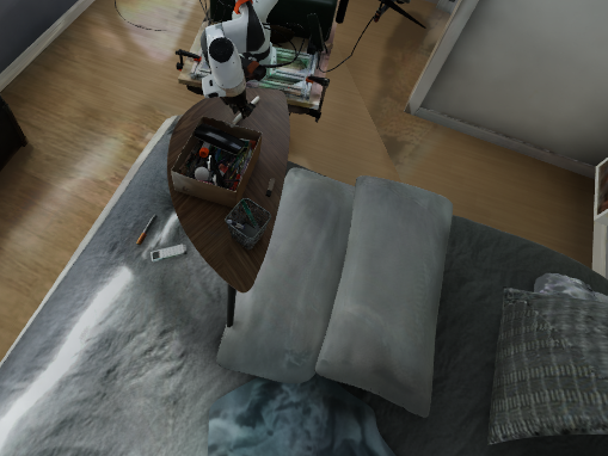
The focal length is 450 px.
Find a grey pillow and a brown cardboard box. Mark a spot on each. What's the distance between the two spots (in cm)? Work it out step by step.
Grey pillow: at (361, 349), depth ≈ 138.7 cm
Brown cardboard box: at (225, 193), depth ≈ 128.5 cm
Gap across the image ≈ 63.9 cm
Depth gap = 138.7 - 128.5 = 10.2 cm
Distance = √(gap across the image² + depth gap²) = √(63.9² + 10.2²) = 64.7 cm
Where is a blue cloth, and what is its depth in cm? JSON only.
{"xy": [251, 438], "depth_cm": 139.7}
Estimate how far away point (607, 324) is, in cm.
133.5
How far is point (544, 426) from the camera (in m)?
1.243
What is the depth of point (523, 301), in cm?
154.0
